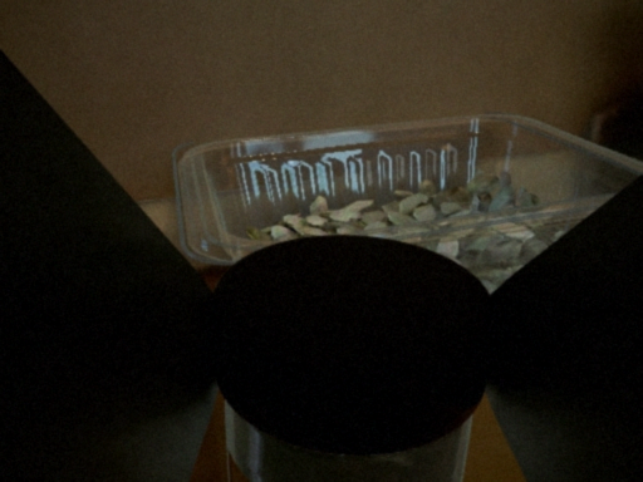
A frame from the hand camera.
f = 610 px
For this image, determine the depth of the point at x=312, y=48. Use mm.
313
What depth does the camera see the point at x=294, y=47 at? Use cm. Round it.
31
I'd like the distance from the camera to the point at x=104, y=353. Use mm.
52
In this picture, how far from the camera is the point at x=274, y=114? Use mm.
320
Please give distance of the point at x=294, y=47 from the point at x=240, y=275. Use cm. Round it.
23
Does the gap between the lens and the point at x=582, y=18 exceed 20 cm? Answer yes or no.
yes
